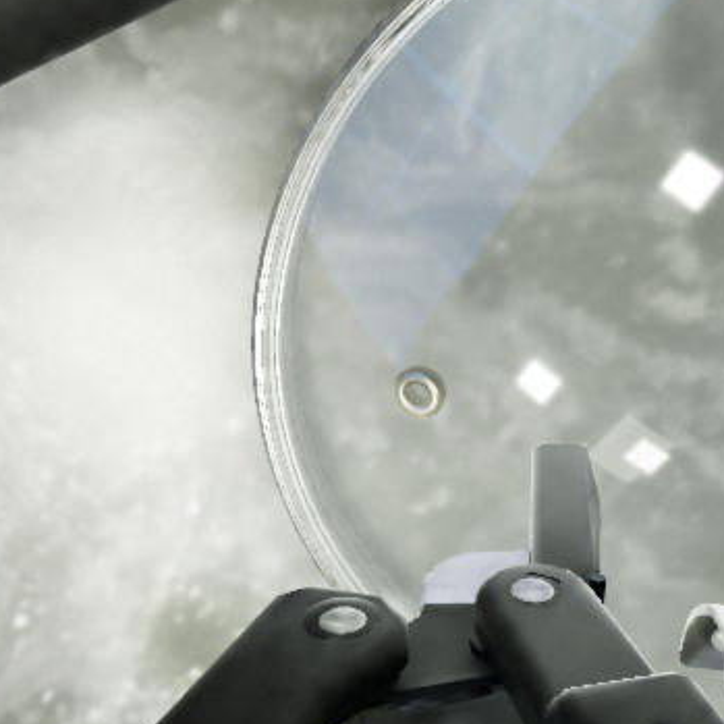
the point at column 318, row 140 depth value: 19.6 centimetres
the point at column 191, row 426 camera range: 23.7 centimetres
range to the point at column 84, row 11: 9.1 centimetres
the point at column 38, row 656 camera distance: 26.5 centimetres
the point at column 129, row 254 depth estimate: 22.5 centimetres
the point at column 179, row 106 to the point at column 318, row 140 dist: 2.9 centimetres
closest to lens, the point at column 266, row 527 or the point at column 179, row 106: the point at column 179, row 106
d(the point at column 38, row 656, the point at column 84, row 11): 19.8 centimetres
